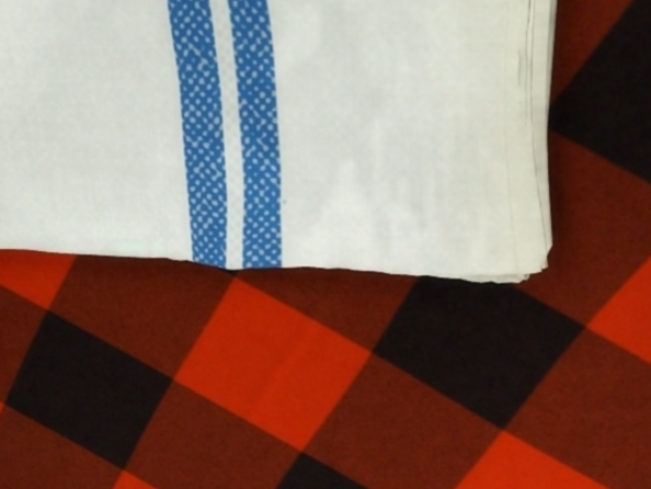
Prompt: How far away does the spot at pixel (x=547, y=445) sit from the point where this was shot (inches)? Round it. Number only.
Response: 13

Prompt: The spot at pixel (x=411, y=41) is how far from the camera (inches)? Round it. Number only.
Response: 11

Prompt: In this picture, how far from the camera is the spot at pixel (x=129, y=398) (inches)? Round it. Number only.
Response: 14

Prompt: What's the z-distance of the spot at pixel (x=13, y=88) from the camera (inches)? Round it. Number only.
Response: 12

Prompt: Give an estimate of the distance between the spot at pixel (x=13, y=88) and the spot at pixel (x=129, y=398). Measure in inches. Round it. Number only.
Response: 4

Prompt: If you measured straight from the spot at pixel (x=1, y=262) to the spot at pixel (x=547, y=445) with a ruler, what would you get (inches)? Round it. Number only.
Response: 6

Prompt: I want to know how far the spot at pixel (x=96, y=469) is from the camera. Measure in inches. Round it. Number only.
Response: 15

